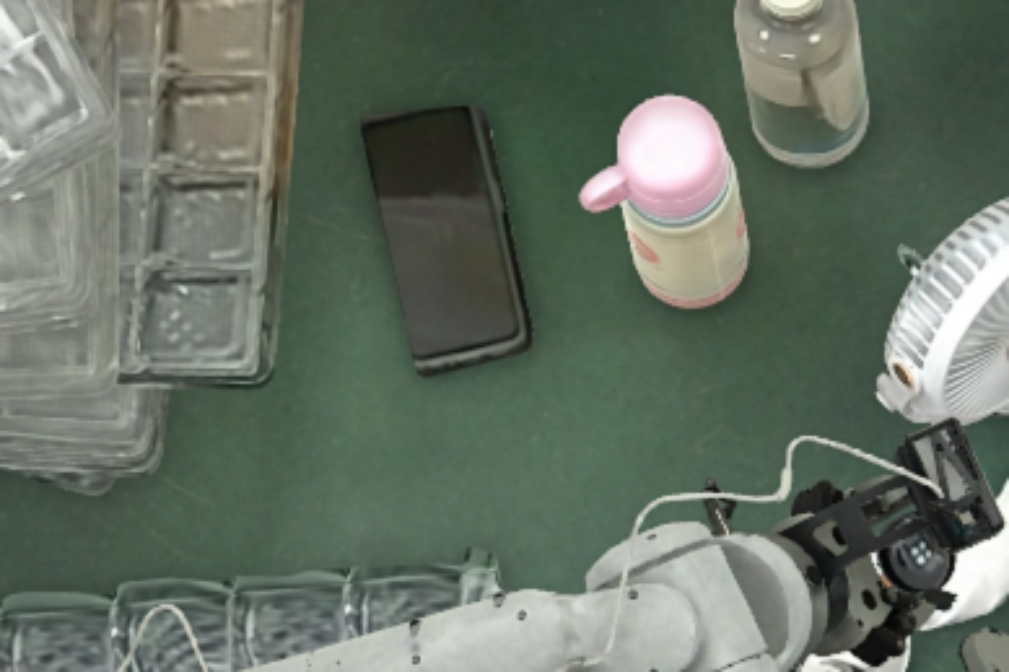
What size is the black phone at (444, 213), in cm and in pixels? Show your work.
Physical size ≈ 16.6 cm
Opposite edges: (421, 109), (478, 365)
Size in pixels = √((478 − 421)² + (365 − 109)²) = 262 px
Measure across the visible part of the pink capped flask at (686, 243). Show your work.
Physical size ≈ 7.5 cm
Opposite edges: (635, 266), (744, 218)
Size in pixels = √((744 − 635)² + (266 − 218)²) = 119 px
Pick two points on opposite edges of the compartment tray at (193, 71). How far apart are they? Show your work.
Physical size ≈ 10.1 cm
Opposite edges: (119, 174), (290, 176)
Size in pixels = √((290 − 119)² + (176 − 174)²) = 171 px
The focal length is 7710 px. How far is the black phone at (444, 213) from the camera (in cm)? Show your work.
Depth = focal length × physical size ÷ size in pixels = 7710 × 16.6 ÷ 262 = 488.5 cm
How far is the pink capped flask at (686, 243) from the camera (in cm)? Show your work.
Depth = focal length × physical size ÷ size in pixels = 7710 × 7.5 ÷ 119 = 485.9 cm
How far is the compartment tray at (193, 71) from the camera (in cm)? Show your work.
Depth = focal length × physical size ÷ size in pixels = 7710 × 10.1 ÷ 171 = 455.4 cm
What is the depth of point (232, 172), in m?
4.505
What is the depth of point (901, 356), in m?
4.434
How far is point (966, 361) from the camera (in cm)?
442.5
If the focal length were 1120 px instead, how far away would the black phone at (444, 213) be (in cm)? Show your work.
Depth = focal length × physical size ÷ size in pixels = 1120 × 16.6 ÷ 262 = 71.0 cm
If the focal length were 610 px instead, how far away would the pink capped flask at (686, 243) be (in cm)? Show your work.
Depth = focal length × physical size ÷ size in pixels = 610 × 7.5 ÷ 119 = 38.4 cm
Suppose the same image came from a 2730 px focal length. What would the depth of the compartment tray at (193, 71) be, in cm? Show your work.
Depth = focal length × physical size ÷ size in pixels = 2730 × 10.1 ÷ 171 = 161.2 cm
